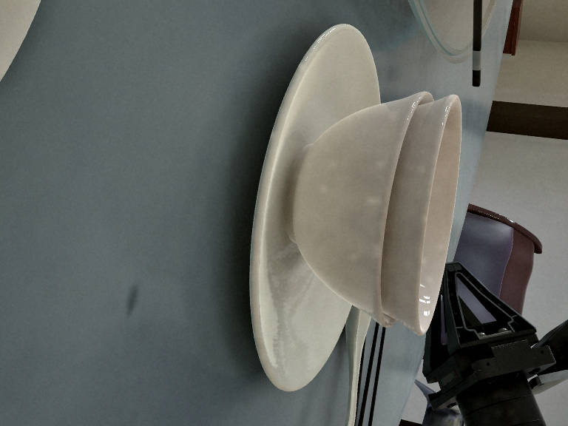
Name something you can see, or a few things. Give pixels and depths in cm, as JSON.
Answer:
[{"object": "glass turntable", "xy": [448, 40], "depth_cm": 46.7}, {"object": "white bowl", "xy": [322, 176], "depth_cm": 27.8}]

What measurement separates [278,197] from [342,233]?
0.136 feet

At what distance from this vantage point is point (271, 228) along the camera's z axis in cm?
29.4

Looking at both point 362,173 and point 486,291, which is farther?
point 486,291

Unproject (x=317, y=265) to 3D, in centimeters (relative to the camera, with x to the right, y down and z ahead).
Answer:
(1.5, 2.4, 29.0)

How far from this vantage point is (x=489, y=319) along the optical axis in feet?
4.300

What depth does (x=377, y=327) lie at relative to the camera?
1.831 feet

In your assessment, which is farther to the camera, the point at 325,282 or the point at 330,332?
the point at 330,332

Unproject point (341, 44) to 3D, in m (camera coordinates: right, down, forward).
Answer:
(0.027, -0.081, 0.309)

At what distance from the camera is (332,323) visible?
0.376 m

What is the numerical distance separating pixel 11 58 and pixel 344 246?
17.2 centimetres

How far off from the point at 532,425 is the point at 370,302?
269 mm

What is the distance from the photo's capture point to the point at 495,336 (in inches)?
19.16

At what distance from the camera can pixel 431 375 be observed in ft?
1.739

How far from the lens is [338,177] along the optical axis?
271 mm

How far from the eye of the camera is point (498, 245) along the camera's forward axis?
1.444 m

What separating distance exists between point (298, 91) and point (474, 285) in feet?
1.028

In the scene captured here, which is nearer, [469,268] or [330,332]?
[330,332]
